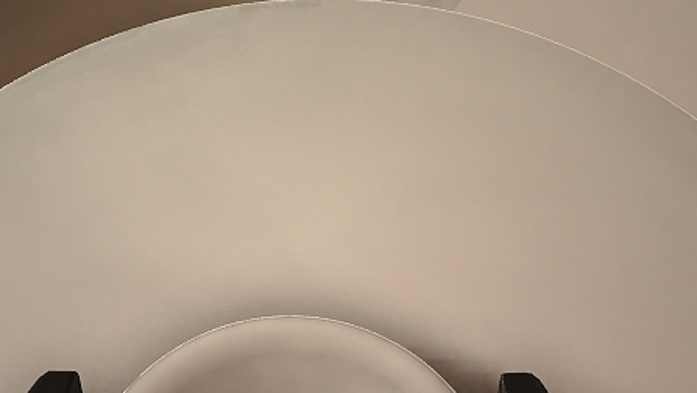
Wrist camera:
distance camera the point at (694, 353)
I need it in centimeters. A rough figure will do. Somewhere near 14 centimeters.
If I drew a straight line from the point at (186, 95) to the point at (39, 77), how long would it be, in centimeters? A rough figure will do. Estimated: 2 centimeters.
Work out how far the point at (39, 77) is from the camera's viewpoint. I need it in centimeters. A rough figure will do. I'd estimate 16 centimeters.
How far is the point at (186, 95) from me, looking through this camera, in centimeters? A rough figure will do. Its depth is about 15 centimeters.
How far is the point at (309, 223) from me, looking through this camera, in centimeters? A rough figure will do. I'd estimate 14 centimeters.
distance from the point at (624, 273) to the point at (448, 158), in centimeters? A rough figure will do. Straight line: 2 centimeters.
